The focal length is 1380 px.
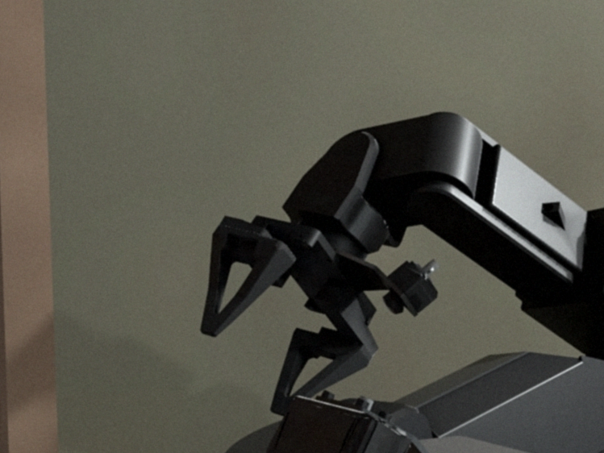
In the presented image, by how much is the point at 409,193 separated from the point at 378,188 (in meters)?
0.027

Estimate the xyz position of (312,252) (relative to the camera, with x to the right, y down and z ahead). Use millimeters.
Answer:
(8, 19, 989)

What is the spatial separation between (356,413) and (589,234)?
17.48 inches

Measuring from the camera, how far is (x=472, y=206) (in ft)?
3.259

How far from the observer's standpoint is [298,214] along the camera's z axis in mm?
1016

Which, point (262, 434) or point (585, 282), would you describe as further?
point (585, 282)

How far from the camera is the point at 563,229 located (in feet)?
3.419

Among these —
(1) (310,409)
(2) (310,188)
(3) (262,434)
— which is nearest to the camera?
(1) (310,409)

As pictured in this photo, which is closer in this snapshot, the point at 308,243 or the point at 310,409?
the point at 310,409

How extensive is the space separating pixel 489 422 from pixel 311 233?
0.182 m

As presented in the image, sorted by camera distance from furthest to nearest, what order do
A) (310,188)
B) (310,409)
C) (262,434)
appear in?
1. (310,188)
2. (262,434)
3. (310,409)

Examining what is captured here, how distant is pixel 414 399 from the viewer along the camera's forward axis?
980 millimetres

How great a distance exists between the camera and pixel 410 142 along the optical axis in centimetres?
101.2

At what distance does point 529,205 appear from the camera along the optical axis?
102.7cm

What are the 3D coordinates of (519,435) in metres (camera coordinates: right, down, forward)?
(0.154, 0.148, 0.973)

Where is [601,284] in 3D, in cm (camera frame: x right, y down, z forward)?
(22.2, 4.3, 101.8)

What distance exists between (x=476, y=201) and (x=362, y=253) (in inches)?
3.65

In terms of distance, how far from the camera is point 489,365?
1008 mm

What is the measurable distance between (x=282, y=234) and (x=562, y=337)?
26.1 cm

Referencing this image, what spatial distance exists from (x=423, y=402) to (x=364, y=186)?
0.163m

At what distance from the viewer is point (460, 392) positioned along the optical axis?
971 mm

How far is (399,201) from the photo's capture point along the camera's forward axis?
101.6 centimetres
